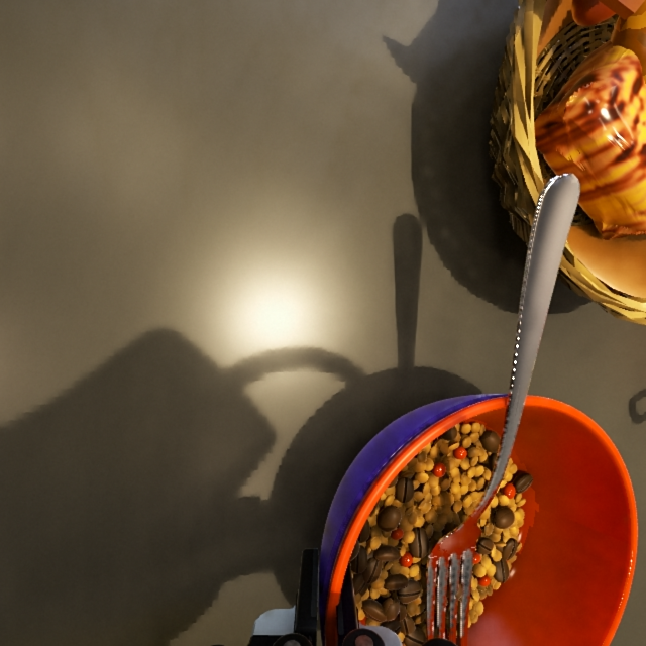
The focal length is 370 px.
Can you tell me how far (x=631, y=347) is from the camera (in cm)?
23.9

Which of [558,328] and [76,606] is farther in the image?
[558,328]

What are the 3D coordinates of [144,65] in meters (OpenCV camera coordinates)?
(-0.072, -0.105, 0.150)

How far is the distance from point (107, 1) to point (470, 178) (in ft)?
0.588

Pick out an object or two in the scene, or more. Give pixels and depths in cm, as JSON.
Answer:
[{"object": "silver utensil", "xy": [547, 249], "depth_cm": 12.0}]

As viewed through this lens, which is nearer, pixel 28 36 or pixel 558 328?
pixel 28 36

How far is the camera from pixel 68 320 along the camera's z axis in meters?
0.147

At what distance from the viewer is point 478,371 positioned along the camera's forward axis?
0.674 feet

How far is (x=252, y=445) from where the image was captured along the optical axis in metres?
0.170

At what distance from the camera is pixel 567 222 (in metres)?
0.119

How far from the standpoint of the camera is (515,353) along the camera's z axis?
0.126m

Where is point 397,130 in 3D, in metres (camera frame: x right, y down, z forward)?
(0.037, -0.096, 0.184)

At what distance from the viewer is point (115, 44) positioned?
5.78 inches

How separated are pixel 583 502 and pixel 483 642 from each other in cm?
8.1

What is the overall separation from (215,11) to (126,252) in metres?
0.109

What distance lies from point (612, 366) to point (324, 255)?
0.663 feet

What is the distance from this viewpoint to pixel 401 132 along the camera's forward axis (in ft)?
0.606
